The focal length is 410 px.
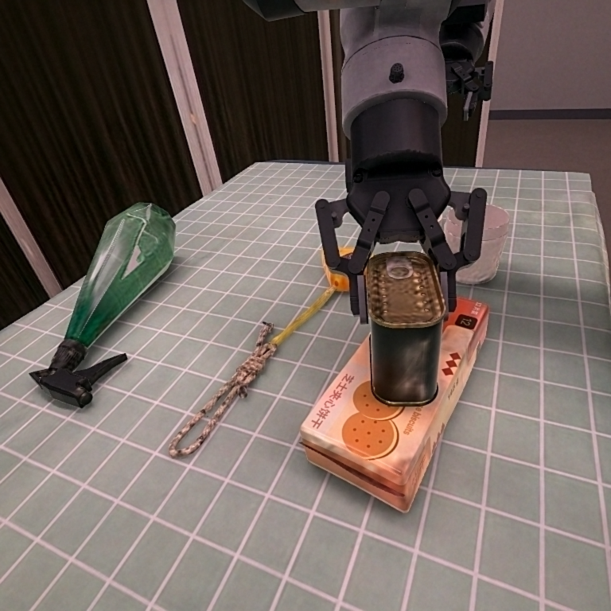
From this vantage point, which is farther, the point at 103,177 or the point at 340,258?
the point at 103,177

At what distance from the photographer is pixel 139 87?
1.007 metres

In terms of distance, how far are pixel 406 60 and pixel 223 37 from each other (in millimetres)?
936

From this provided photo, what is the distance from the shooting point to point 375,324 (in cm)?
29.1

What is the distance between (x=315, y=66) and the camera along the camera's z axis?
1.251 meters

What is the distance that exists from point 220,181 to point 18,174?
488 millimetres

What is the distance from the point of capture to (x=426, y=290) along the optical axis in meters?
0.314

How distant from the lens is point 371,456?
0.296 m

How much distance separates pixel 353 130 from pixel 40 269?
1.068 meters

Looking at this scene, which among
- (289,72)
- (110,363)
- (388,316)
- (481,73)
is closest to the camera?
(388,316)

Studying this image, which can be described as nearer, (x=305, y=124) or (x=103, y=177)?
(x=103, y=177)

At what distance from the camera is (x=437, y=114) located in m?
0.333

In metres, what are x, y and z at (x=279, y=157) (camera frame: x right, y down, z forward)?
(-0.081, -0.464, 1.298)

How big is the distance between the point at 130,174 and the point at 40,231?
27.5cm

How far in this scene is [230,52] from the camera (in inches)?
42.68

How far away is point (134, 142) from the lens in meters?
1.059

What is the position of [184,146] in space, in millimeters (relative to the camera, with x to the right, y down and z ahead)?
(-325, -425, 1112)

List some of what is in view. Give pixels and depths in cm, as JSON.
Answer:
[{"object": "yellow tape measure", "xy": [338, 280], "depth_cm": 52.6}, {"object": "green spray bottle", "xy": [141, 246], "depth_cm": 55.4}]
